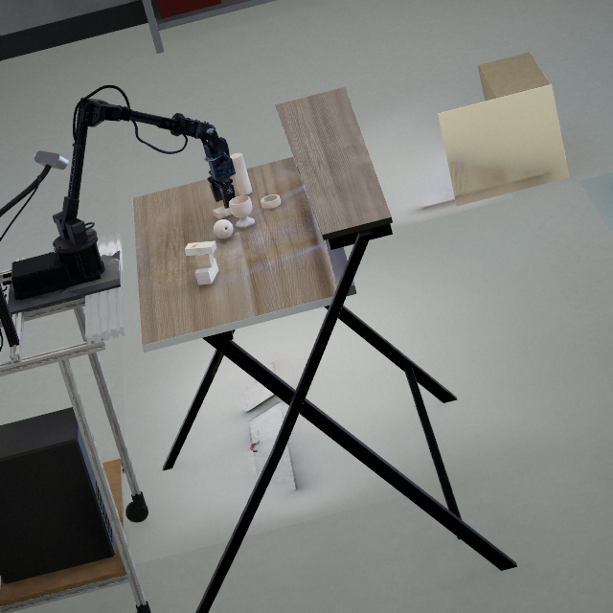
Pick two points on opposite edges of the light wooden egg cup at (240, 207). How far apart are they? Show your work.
Real size ~ 7.2 cm
Endpoints: (237, 196), (247, 226)
Size in the image = sqrt((247 - 237)**2 + (226 - 196)**2) = 32 px
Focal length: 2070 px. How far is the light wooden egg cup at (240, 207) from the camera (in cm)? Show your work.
Depth = focal length * real size / size in the image = 2070 * 7.2 / 32 = 465.8 cm
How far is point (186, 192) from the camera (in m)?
4.759
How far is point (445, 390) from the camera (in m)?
5.072
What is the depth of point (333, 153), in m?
4.386
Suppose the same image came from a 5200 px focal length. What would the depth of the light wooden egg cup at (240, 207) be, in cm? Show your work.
Depth = focal length * real size / size in the image = 5200 * 7.2 / 32 = 1170.0 cm
